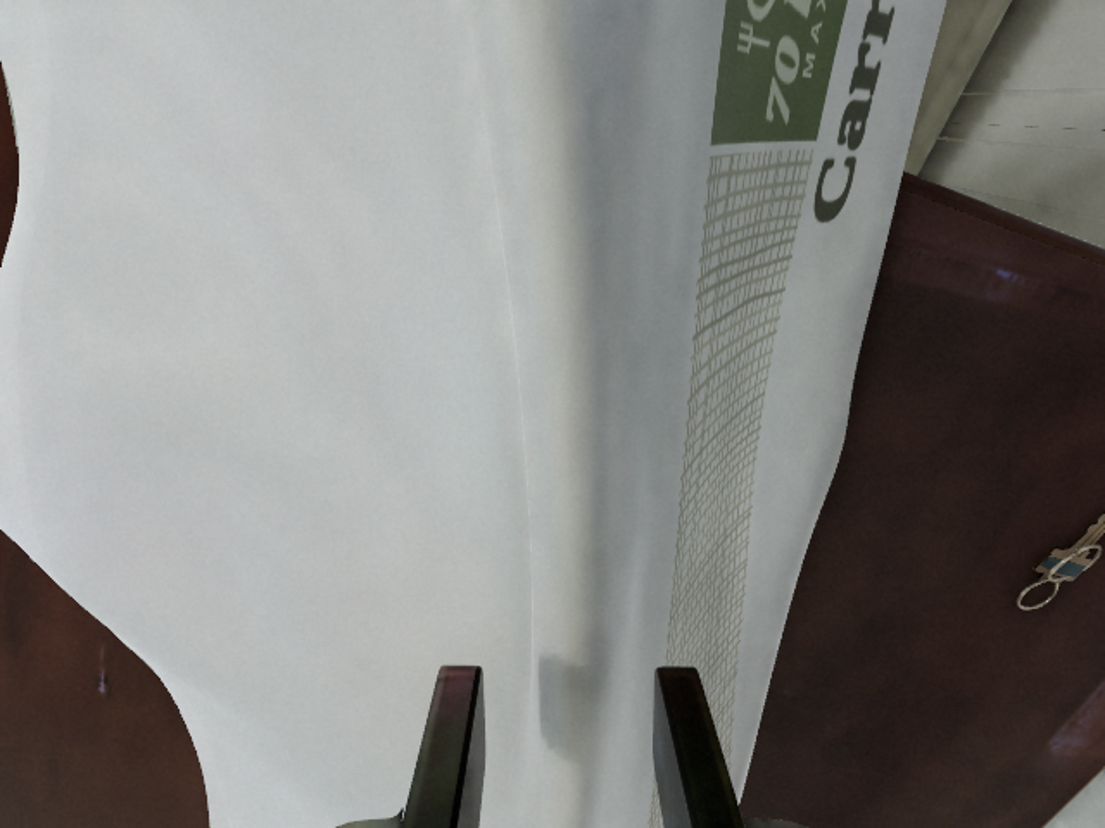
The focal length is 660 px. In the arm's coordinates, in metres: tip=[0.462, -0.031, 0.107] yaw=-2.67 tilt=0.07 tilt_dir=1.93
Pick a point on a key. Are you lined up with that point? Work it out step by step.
Key: at (1062, 564)
Going straight down, the gripper lands at: (567, 673)
Error right in the picture ≈ 0.257 m
Error up in the picture ≈ -0.119 m, ignoring height (the point only appears above the landing spot because of the viewpoint)
Picture right, in the arm's axes = (cos(yaw), sin(yaw)) = (cos(-2.67), sin(-2.67)) = (-0.891, -0.454)
Picture up, in the arm's axes = (-sin(yaw), cos(yaw)) = (0.454, -0.891)
Move = error right × picture right + error up × picture up = 0.257 × (-0.891, -0.454) + (-0.119) × (0.454, -0.891) = (-0.283, -0.011) m
Goal = tip + move = (0.462, -0.031) + (-0.283, -0.011) = (0.179, -0.042) m
Distance to move = √((-0.283)² + (-0.011)²) = 0.283 m
Lined up (within 0.02 m)? 0.283 ≥ 0.02, so no
